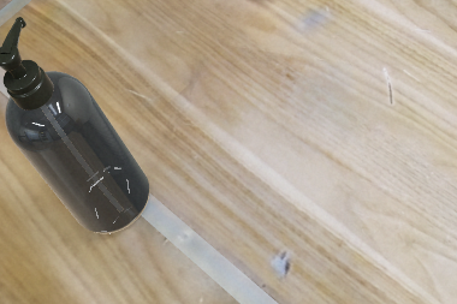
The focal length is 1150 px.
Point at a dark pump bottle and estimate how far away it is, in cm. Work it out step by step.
Location: (90, 186)
Edge pixels: (27, 158), (97, 102)
Size in the image = √((97 - 27)² + (158 - 102)²) = 90 px
True size ≈ 6.3 cm
Depth = focal length × true size / size in the image = 1150 × 6.3 / 90 = 80.5 cm
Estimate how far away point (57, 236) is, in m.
0.926
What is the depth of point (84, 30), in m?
1.069
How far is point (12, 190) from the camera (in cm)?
96.8
